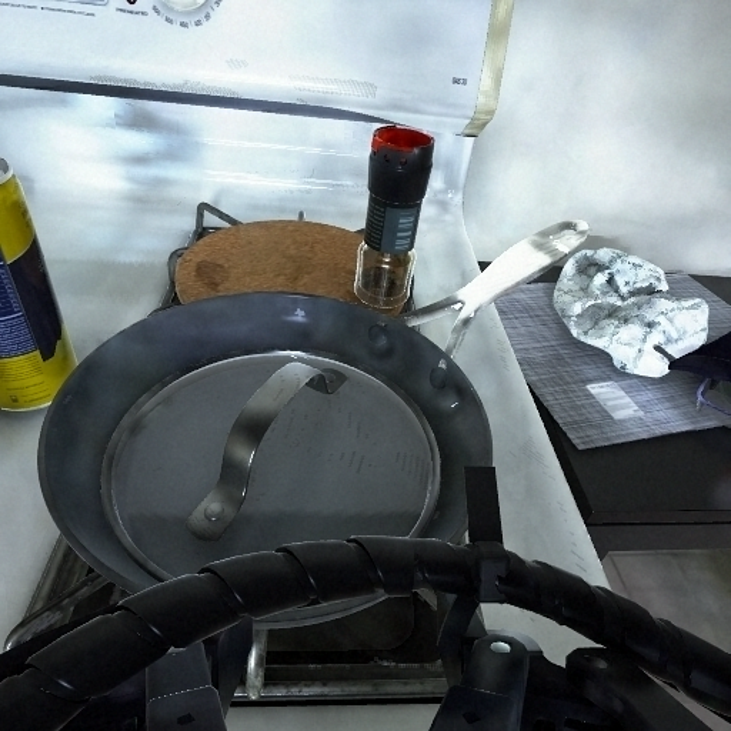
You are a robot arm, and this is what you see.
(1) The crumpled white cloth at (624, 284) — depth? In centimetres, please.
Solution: 79.3 centimetres
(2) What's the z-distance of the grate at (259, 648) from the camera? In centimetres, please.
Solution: 22.0 centimetres
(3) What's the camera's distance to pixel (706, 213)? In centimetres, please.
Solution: 89.9 centimetres
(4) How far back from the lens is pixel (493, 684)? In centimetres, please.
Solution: 10.1 centimetres
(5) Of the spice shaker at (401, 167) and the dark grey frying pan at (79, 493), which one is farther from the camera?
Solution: the spice shaker
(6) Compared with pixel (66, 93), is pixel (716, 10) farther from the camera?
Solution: yes
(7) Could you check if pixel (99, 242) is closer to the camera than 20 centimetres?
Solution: no
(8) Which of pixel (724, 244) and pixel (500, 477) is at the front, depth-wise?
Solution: pixel (500, 477)
